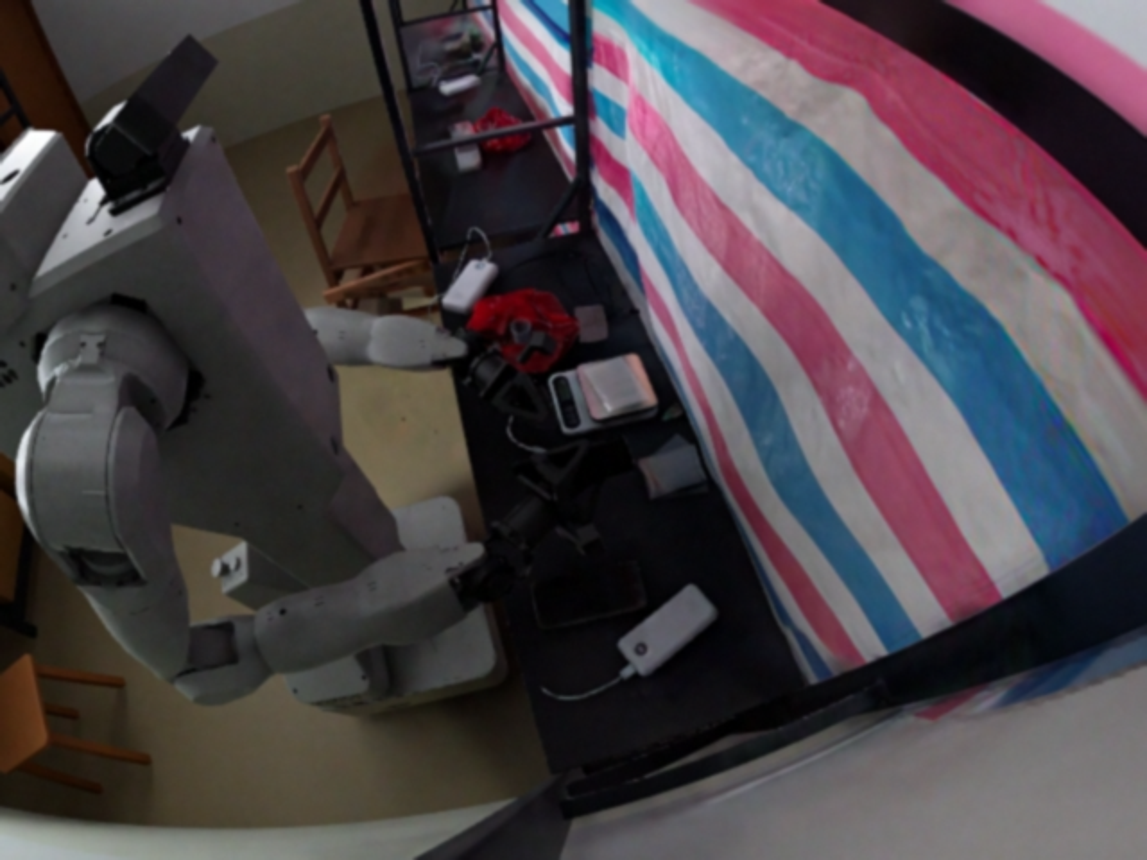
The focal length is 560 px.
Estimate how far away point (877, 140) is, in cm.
35.3
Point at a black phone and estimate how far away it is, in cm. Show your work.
Location: (624, 592)
Edges: (534, 607), (643, 584)
Size in the image = √((643 - 534)² + (607 - 584)²) = 111 px
Actual size ≈ 17.1 cm
Depth = focal length · actual size / size in the image = 560 · 17.1 / 111 = 86.3 cm
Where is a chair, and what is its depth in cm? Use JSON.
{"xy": [393, 224], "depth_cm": 177.1}
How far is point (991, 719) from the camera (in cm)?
26.2
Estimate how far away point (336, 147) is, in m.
1.636
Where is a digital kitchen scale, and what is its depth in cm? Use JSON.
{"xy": [576, 420], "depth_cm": 99.6}
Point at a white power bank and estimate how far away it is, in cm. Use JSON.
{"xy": [642, 649], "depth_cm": 76.4}
